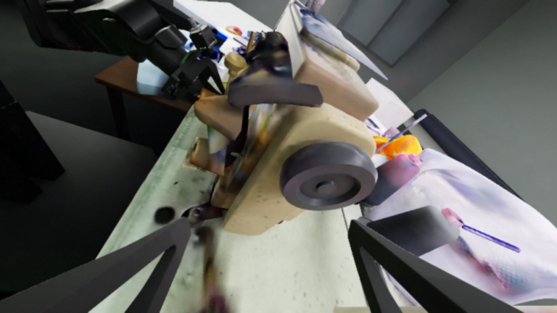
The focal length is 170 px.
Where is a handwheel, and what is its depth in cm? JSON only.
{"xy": [315, 178], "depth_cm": 15.4}
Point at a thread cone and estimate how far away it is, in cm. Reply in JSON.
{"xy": [390, 182], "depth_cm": 37.0}
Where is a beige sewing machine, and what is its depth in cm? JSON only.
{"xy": [304, 78], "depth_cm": 14.9}
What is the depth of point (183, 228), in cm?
9.8
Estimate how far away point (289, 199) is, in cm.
17.1
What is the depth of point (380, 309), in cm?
7.5
